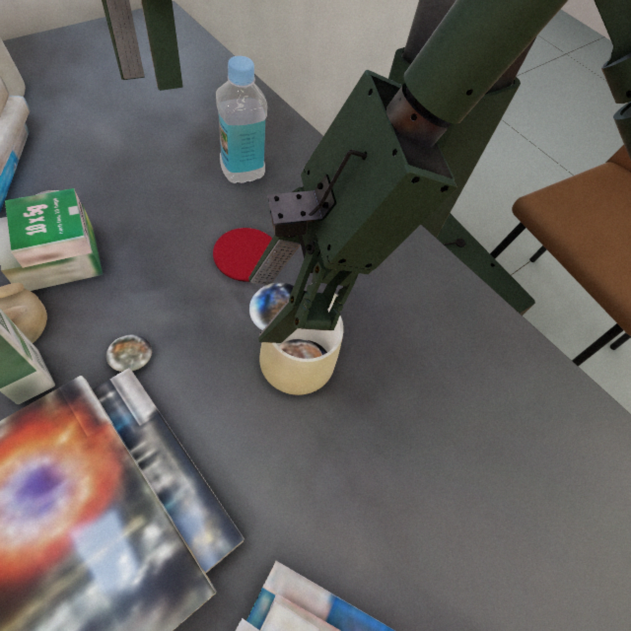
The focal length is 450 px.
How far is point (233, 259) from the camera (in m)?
0.598
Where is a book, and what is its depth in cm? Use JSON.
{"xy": [290, 580], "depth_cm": 38.8}
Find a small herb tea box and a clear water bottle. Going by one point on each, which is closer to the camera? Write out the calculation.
Small herb tea box: at (63, 235), depth ≈ 49.8 cm
Clear water bottle: at (236, 141), depth ≈ 60.3 cm
Compare the depths: 49.8 < 60.3
Closer: small herb tea box
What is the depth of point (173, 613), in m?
0.359
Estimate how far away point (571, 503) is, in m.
0.497
